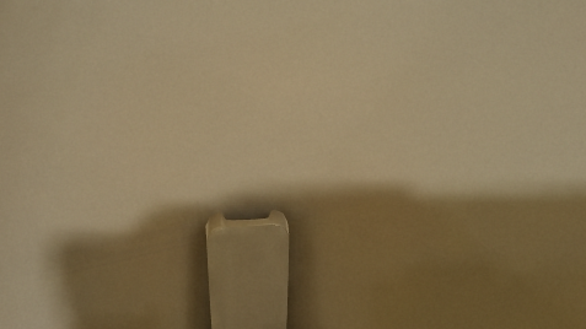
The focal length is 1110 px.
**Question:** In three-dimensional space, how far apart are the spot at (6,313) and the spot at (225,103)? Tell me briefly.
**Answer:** Around 1.7 inches, point to point.

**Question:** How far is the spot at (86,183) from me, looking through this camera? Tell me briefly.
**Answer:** Roughly 4.8 inches.

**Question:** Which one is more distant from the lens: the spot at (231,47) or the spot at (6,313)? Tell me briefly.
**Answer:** I'd go with the spot at (6,313).

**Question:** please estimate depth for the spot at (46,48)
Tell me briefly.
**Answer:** The depth is 4.3 inches.

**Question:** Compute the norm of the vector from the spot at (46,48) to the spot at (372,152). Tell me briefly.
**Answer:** It's about 1.5 inches.

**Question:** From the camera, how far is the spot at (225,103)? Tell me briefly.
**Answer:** 4.6 inches.

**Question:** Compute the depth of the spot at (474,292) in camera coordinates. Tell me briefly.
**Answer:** Roughly 5.5 inches.

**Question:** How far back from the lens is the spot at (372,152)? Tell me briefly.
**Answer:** The camera is 4.8 inches from the spot at (372,152).

